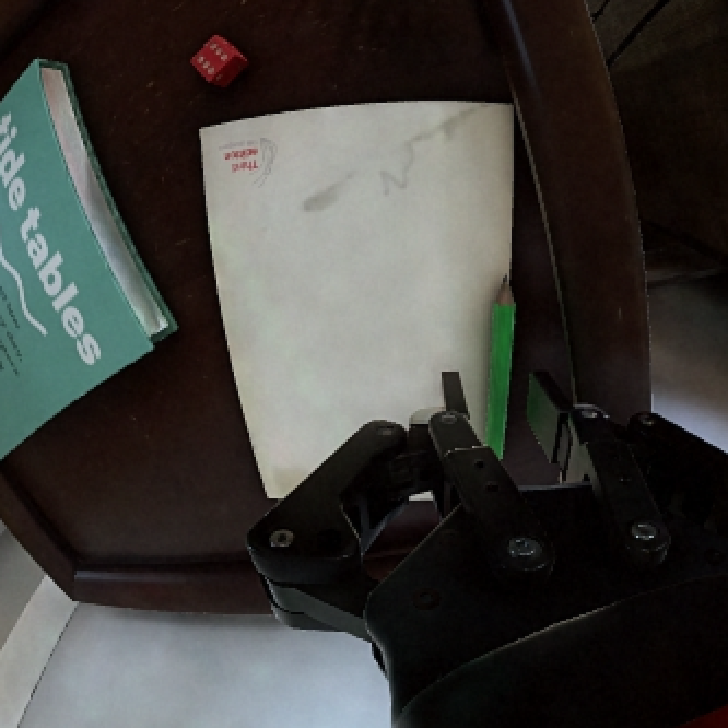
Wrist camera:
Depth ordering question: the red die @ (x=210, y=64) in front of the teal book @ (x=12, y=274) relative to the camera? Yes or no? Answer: Yes.
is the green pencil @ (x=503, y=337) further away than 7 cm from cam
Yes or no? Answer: Yes.
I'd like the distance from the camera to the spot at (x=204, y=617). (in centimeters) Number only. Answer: 30.4
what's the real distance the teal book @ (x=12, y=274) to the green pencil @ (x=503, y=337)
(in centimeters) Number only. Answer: 24.6
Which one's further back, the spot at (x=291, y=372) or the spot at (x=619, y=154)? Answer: spot at (x=291, y=372)
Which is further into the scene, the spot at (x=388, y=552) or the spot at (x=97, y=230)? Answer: spot at (x=388, y=552)
